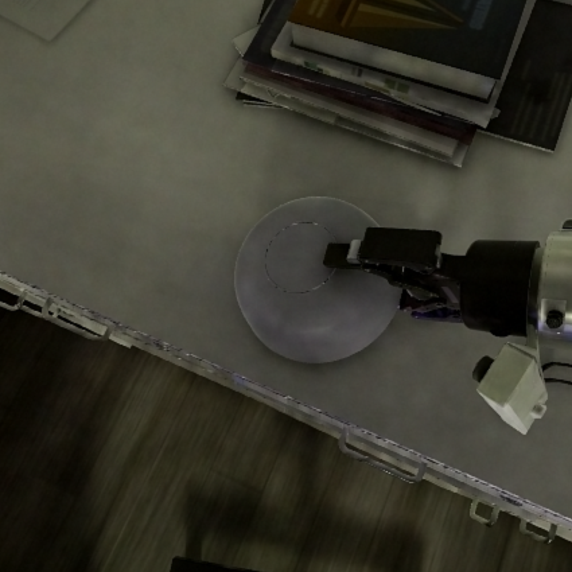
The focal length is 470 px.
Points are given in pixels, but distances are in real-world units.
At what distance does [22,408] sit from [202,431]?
53.8cm

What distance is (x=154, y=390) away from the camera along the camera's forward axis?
136.5 centimetres

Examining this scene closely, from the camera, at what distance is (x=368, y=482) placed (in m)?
1.227

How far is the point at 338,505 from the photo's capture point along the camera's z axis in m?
1.217

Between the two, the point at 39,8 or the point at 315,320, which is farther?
the point at 39,8

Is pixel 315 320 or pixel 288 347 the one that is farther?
pixel 288 347

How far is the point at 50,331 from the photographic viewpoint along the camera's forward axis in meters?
1.456

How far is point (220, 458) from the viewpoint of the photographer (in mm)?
1286

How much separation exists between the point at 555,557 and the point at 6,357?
160.3cm

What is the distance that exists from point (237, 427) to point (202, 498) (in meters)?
0.204

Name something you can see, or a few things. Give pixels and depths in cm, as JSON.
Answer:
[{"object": "thin book", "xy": [407, 89], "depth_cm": 53.2}, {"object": "thin magazine", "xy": [308, 74], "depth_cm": 56.1}, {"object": "thick book", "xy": [435, 23], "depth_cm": 51.3}]

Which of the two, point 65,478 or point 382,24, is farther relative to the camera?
point 65,478

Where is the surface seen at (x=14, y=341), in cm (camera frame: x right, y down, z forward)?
(-81.9, 17.1, 145.8)

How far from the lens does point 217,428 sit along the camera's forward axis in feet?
4.306

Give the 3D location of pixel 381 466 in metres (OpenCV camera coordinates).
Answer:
(0.117, 0.220, 0.562)

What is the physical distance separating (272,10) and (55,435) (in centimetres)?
124.8

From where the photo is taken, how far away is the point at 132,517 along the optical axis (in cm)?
126.0

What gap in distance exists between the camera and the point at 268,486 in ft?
4.101
